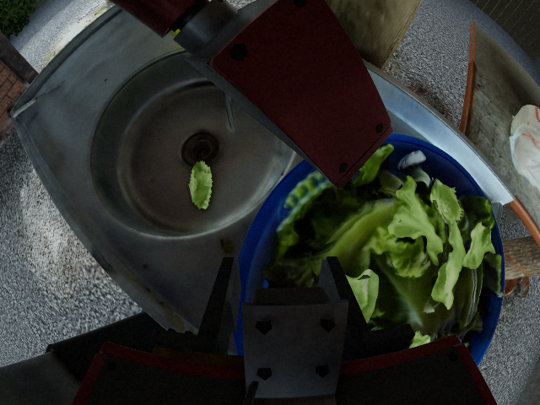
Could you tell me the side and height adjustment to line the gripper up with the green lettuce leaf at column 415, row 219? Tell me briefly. Approximately 12.1 centimeters right and 1.6 centimeters up.
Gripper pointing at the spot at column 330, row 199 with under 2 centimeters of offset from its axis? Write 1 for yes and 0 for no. 0
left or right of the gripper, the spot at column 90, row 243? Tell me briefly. That's left.
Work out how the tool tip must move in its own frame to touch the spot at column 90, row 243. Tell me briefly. Shift 27.2 centimeters left, 6.2 centimeters down and 11.0 centimeters forward.
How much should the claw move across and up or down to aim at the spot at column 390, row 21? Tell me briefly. Adjust 17.9 centimeters right and 25.9 centimeters up.
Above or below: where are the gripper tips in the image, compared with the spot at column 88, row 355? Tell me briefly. In the image, the gripper tips are above the spot at column 88, row 355.
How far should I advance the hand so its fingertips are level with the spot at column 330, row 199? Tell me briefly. Around 8.6 centimeters to go.
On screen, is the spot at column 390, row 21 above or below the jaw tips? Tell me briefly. In the photo, the spot at column 390, row 21 is above the jaw tips.
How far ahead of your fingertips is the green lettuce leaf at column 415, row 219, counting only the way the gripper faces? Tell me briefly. 4.3 centimeters.
